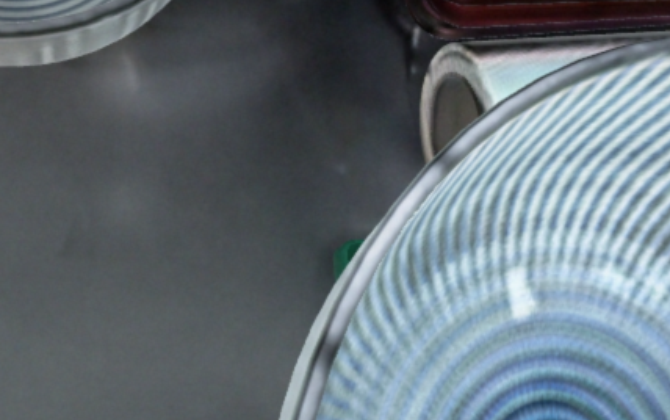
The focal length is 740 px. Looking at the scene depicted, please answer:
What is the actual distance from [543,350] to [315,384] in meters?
0.094

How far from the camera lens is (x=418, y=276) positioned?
0.149 m

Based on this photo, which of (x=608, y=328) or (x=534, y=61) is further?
(x=534, y=61)

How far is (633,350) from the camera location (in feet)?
0.569

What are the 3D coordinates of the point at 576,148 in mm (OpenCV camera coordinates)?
(47, -12, 145)

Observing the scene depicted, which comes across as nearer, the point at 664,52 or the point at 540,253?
the point at 664,52

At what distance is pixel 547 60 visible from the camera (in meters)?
0.276

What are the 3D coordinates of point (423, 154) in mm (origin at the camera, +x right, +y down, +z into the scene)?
(38, -24, 321)

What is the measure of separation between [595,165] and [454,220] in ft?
0.105

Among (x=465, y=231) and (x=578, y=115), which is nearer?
(x=578, y=115)

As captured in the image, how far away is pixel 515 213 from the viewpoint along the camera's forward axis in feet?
0.514

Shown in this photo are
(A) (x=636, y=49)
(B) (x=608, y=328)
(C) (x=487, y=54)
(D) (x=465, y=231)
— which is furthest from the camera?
(C) (x=487, y=54)

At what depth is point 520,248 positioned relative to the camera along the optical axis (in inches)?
6.37

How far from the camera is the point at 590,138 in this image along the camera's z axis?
14.3cm

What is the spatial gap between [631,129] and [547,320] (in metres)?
0.048

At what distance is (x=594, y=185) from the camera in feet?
0.519

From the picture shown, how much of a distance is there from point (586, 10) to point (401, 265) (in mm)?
214

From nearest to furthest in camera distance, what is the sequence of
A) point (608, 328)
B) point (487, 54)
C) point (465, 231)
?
point (465, 231)
point (608, 328)
point (487, 54)

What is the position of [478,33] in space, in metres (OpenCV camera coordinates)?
(0.059, -0.072, 0.310)

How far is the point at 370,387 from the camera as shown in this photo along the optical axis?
0.147 meters

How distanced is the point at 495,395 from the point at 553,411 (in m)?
0.016

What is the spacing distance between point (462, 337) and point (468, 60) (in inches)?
5.64

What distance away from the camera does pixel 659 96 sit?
0.430 feet
